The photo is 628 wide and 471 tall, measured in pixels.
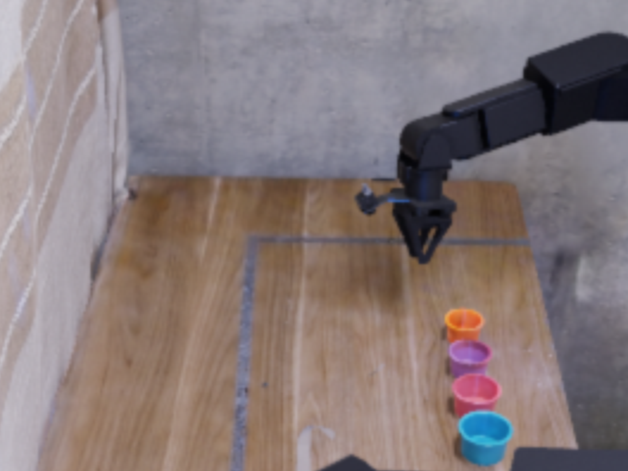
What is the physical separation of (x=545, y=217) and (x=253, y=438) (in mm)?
928

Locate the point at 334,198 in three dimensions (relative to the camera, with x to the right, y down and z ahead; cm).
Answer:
(3.7, -6.8, 236.7)

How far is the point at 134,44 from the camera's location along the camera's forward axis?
7.567ft

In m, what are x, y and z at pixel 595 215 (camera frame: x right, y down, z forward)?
(0.540, -0.038, 2.468)

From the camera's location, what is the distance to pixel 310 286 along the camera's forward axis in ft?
6.933

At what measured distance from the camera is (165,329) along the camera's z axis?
2.003 metres

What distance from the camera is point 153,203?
234.4 centimetres

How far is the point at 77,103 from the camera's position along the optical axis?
1.980 meters

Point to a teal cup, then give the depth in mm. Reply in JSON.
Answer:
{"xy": [498, 431], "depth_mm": 1769}

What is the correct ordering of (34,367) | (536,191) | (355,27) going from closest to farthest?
(34,367), (355,27), (536,191)

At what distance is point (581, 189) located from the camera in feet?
8.006

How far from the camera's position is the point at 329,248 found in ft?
7.272

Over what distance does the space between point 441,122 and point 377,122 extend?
524 mm

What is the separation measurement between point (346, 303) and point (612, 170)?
0.658m

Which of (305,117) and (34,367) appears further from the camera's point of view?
(305,117)

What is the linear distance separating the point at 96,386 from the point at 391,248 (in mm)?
603

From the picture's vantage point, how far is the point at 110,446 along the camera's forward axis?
5.783ft

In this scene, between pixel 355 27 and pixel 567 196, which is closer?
pixel 355 27
